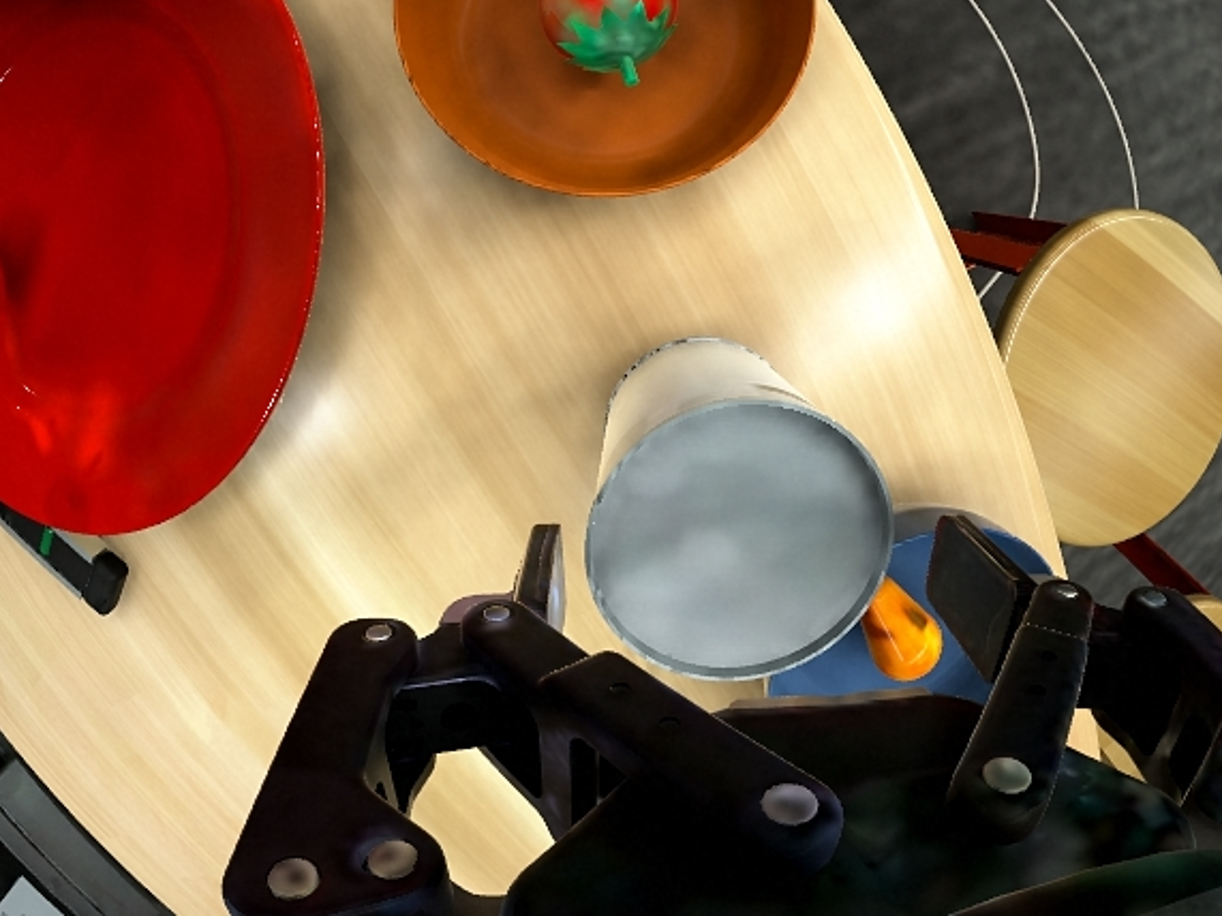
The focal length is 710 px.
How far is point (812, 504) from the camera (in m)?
0.158
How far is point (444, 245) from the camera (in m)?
0.237
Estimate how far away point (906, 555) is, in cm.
25.5
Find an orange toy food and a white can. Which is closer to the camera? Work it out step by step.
Orange toy food: pixel (893, 617), depth: about 23.5 cm
White can: pixel (747, 576), depth: about 16.3 cm
Compare the depths: 16.3 < 23.5
Closer: white can
